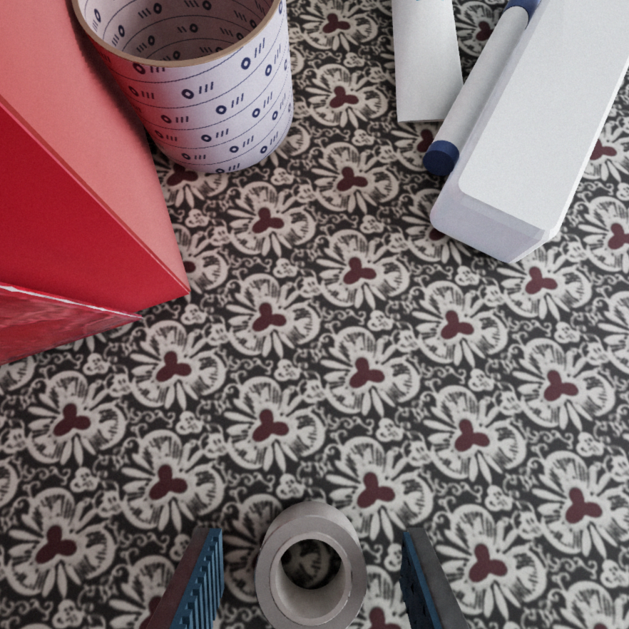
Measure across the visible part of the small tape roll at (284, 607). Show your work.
Physical span ≈ 3.9 cm
Edge pixels: (254, 572), (367, 572)
Apparent span = 367 − 254 = 113 px
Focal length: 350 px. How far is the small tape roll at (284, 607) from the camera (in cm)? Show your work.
Depth = focal length × physical span ÷ apparent span = 350 × 3.9 ÷ 113 = 12.1 cm
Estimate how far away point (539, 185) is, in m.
0.145
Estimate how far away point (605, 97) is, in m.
0.154
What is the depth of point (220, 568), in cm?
12.3
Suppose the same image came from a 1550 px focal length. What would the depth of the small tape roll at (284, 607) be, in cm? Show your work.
Depth = focal length × physical span ÷ apparent span = 1550 × 3.9 ÷ 113 = 53.5 cm
